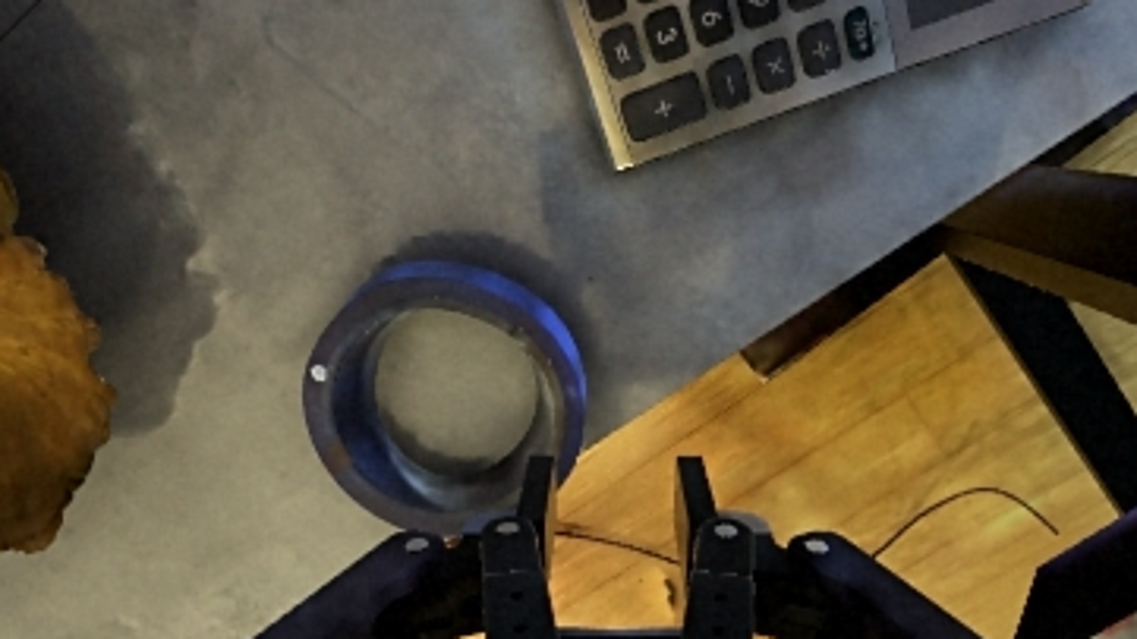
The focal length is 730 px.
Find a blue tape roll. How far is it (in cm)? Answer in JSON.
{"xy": [341, 363], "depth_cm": 24.2}
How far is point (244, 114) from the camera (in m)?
0.24
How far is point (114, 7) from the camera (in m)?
0.23
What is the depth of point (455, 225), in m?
0.25
